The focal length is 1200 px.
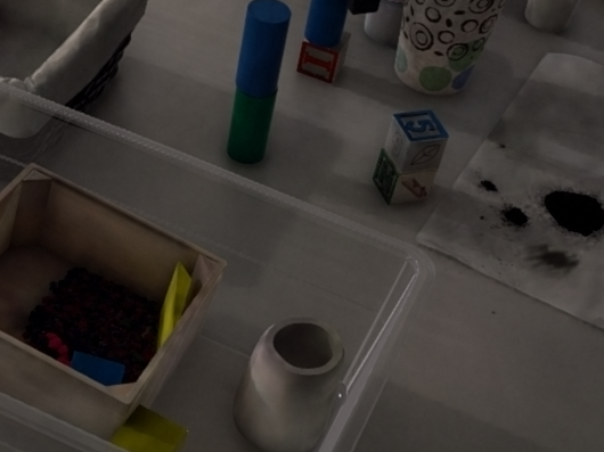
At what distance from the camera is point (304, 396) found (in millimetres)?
642

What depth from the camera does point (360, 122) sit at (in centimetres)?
91.3

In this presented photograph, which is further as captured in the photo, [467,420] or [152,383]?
[467,420]

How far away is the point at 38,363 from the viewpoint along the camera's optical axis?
23.52 inches

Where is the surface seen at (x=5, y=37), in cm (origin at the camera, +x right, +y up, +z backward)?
(-22.4, 14.3, -90.1)

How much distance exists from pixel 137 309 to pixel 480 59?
41.9cm

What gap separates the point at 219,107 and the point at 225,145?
4.3 centimetres

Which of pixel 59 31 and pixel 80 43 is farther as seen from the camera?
pixel 59 31

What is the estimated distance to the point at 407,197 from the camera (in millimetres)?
850

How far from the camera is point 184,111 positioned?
2.914 ft

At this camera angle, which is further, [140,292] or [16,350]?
[140,292]

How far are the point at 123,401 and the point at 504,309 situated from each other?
0.992 feet

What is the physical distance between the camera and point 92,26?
0.80 metres

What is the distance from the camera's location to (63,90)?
779mm

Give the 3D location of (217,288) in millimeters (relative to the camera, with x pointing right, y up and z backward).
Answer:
(-50, -37, -702)

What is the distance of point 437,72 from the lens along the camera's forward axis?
935 millimetres

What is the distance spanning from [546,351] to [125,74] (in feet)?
1.22
